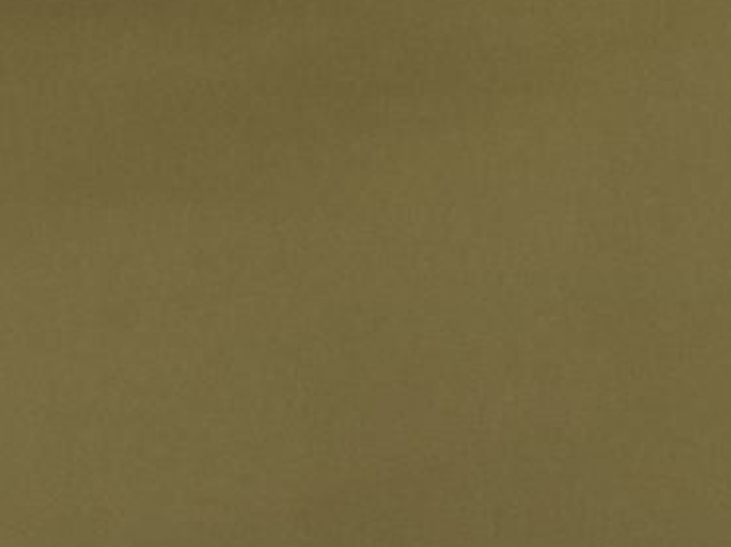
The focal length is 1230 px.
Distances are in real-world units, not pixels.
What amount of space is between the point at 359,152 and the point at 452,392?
0.012 metres

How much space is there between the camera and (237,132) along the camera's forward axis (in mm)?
58

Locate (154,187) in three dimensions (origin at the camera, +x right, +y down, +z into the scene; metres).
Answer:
(-0.010, -0.004, 0.057)

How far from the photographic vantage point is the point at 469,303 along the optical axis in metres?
0.055

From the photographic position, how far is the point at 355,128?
5.8 centimetres

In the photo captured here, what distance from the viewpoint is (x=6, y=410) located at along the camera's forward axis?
5.2cm

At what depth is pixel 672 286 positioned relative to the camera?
0.183 feet

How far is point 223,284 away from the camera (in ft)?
0.180

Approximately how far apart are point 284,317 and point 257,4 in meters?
0.016

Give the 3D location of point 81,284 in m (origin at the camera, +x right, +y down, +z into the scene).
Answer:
(-0.013, 0.000, 0.055)

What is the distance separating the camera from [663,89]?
0.060 m

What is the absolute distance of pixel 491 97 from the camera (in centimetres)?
5.9

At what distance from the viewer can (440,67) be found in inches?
2.35

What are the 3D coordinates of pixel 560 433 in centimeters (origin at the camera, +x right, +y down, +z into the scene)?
(0.8, 0.7, 5.3)

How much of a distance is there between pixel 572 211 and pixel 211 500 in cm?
2.1
